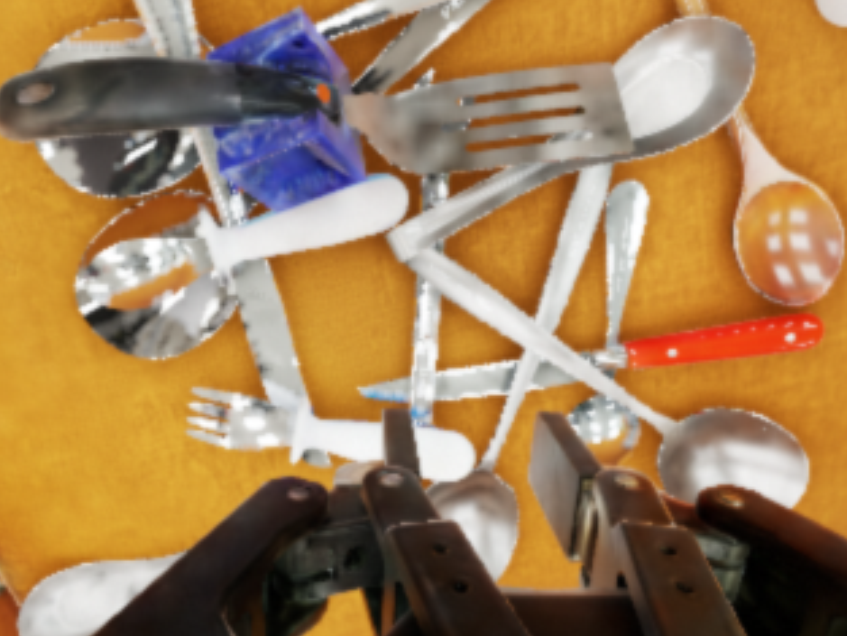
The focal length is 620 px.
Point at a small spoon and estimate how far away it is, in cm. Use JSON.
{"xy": [623, 250], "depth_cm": 27.7}
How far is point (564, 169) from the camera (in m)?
0.262
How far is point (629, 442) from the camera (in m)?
0.310
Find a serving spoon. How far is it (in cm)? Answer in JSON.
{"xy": [718, 431], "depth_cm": 31.3}
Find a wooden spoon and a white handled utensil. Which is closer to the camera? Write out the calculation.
Wooden spoon: at (796, 263), depth ≈ 27.9 cm
White handled utensil: at (136, 274), depth ≈ 23.6 cm
Comparison: 23.6 < 27.9
Closer: white handled utensil
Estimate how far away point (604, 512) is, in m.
0.117
